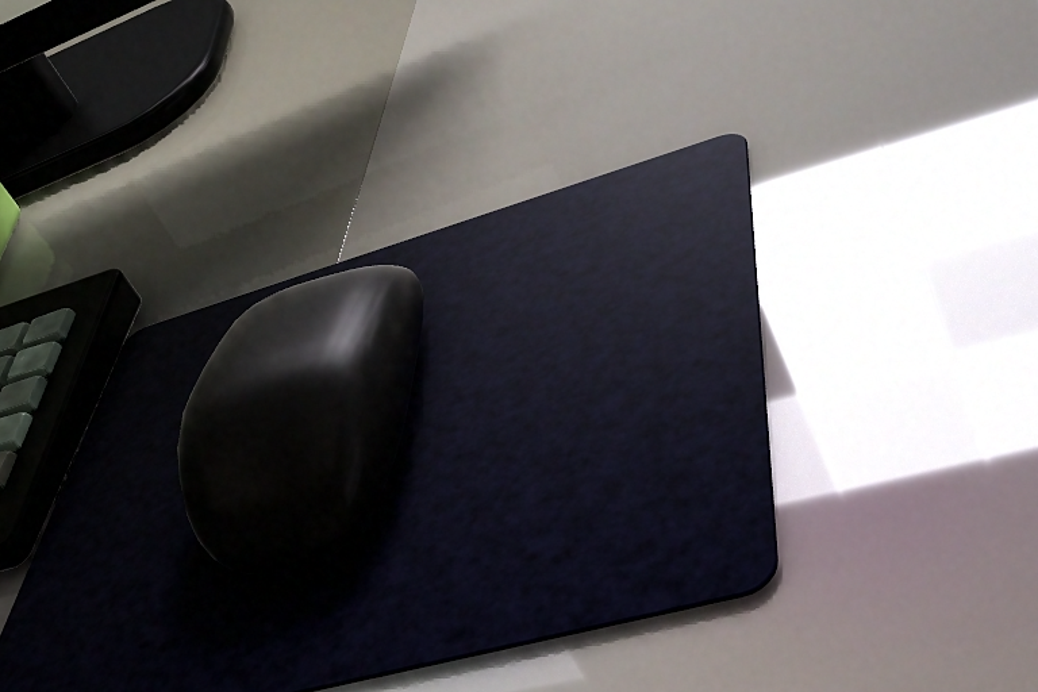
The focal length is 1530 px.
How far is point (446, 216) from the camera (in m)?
0.483
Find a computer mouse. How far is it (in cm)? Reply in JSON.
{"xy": [320, 353], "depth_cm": 38.3}
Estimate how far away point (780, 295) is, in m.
0.380
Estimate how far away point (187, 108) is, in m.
0.642
